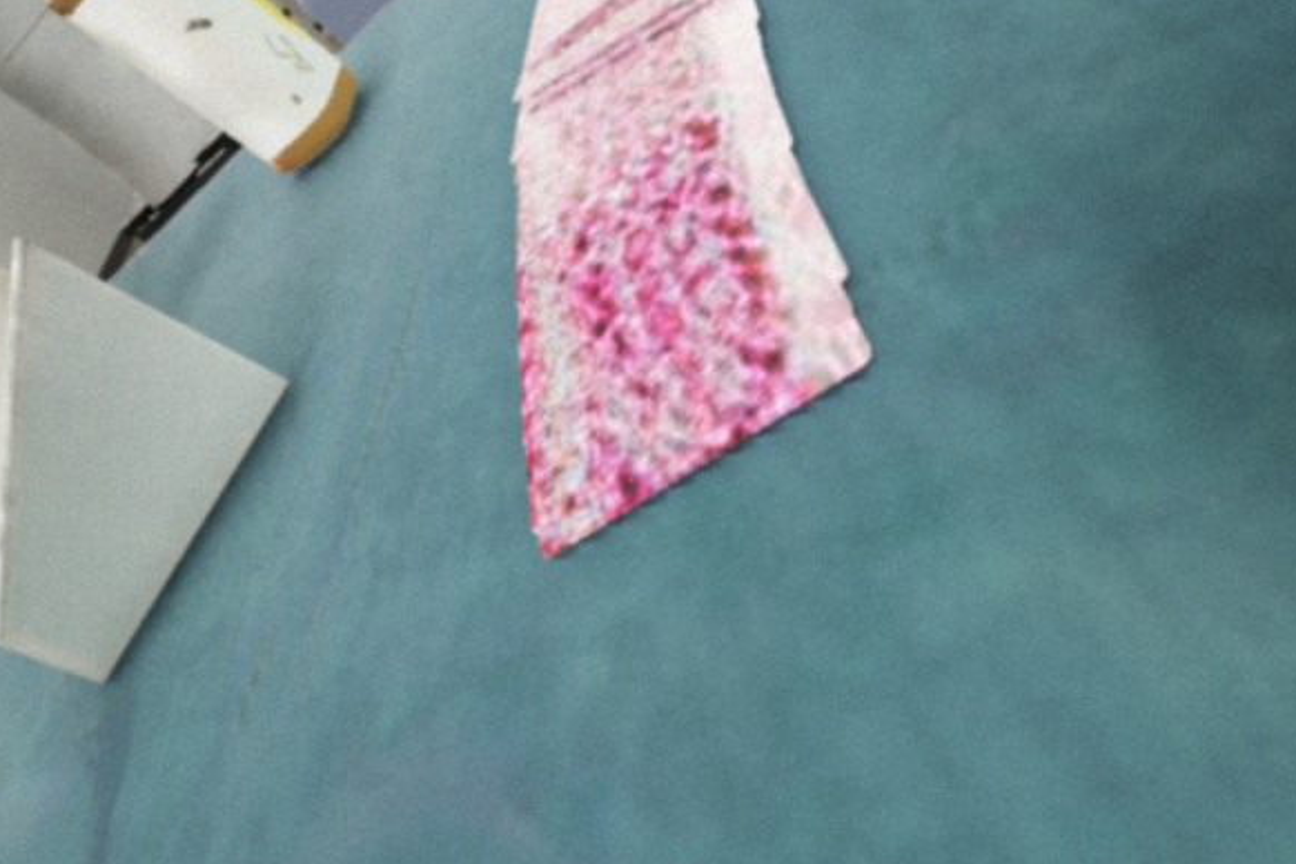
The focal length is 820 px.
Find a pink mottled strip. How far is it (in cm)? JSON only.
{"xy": [644, 397], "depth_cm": 19.0}
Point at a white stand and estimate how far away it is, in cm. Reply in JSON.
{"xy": [79, 450], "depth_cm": 28.6}
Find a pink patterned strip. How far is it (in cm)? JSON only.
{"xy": [560, 152], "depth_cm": 27.6}
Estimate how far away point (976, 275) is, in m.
0.152
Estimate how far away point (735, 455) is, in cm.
16.7
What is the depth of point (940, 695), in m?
0.120
